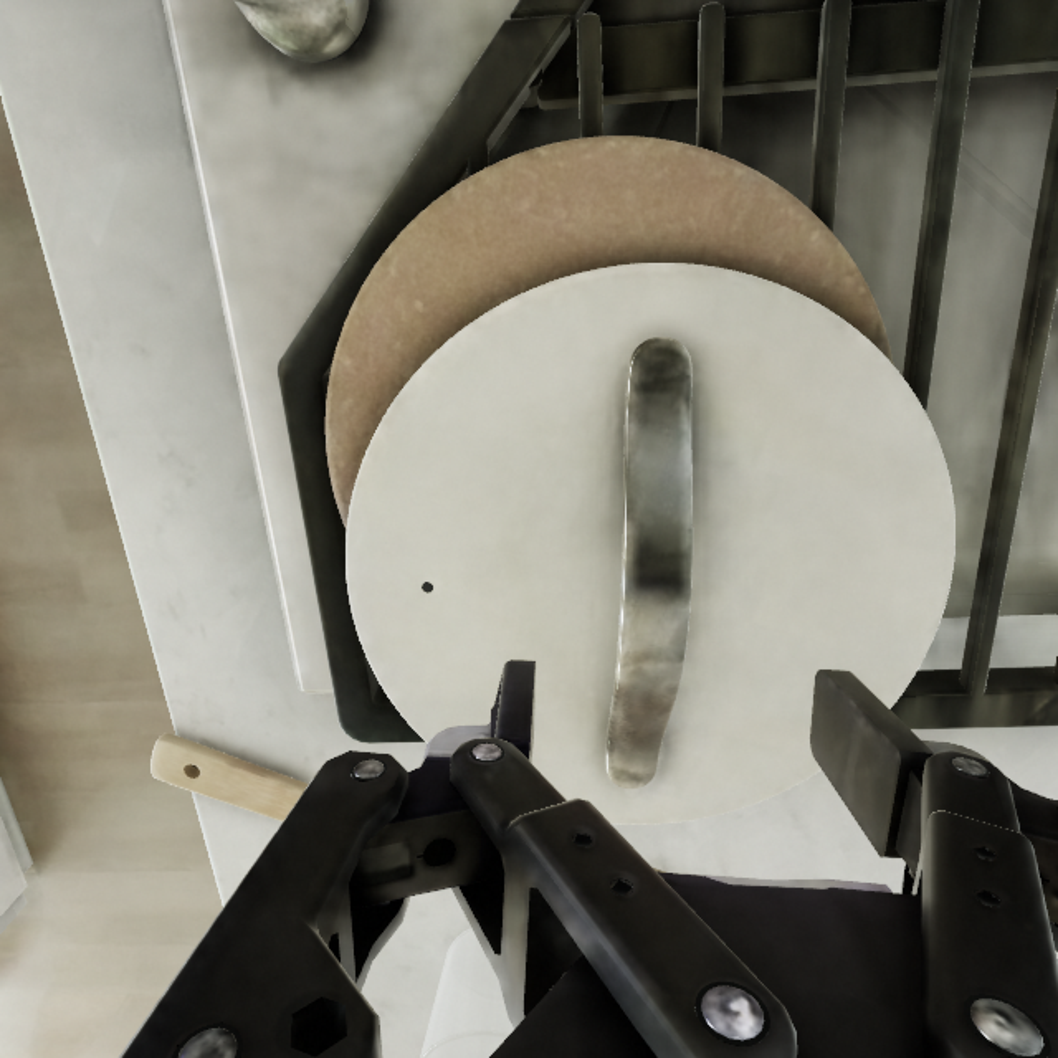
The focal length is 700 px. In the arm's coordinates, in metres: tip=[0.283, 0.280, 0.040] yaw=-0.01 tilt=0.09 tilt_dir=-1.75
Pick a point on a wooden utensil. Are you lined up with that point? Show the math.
Wooden utensil: at (265, 795)
Spot straight below the gripper: (650, 615)
Error right in the image ≈ -0.164 m
Error up in the image ≈ -0.152 m
Image right, in the arm's axes = (cos(yaw), sin(yaw)) = (cos(-0.01), sin(-0.01)) = (1.000, -0.010)
Image up, in the arm's axes = (-sin(yaw), cos(yaw)) = (0.010, 1.000)
Move = error right × image right + error up × image up = -0.164 × (1.000, -0.010) + (-0.152) × (0.010, 1.000) = (-0.166, -0.150) m
Goal = tip + move = (0.283, 0.280) + (-0.166, -0.150) = (0.117, 0.130) m
Distance to move = √((-0.166)² + (-0.150)²) = 0.224 m
Lined up (within 0.02 m)? 0.224 ≥ 0.02, so no
